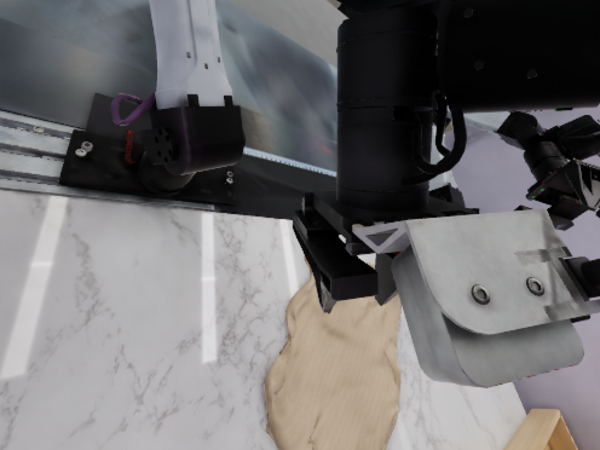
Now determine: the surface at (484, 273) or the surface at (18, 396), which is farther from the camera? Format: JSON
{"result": "surface at (18, 396)"}
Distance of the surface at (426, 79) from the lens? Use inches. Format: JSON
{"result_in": 5.2}
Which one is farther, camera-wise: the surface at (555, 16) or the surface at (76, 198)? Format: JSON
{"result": "surface at (76, 198)"}
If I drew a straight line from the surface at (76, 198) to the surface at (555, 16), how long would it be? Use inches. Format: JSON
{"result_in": 15.9}
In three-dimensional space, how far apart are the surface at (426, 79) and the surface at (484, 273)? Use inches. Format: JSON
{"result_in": 4.1}
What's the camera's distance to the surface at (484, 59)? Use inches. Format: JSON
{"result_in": 3.9}
